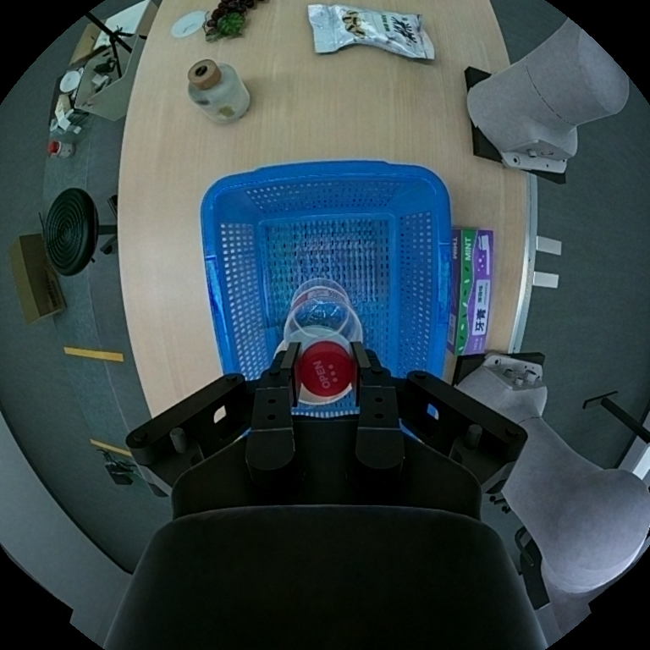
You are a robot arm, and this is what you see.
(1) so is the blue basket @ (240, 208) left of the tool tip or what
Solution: Yep.
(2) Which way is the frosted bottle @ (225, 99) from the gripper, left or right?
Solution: My answer: left.
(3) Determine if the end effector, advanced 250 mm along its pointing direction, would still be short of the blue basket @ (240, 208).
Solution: Nope.
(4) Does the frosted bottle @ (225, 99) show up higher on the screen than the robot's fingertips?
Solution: Yep.
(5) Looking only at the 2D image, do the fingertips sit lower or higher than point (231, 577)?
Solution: The fingertips are higher in the 2D image.
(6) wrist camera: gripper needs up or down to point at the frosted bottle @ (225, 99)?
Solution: I'd say up.
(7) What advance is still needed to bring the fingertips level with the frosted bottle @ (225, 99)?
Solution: Still 178 mm.
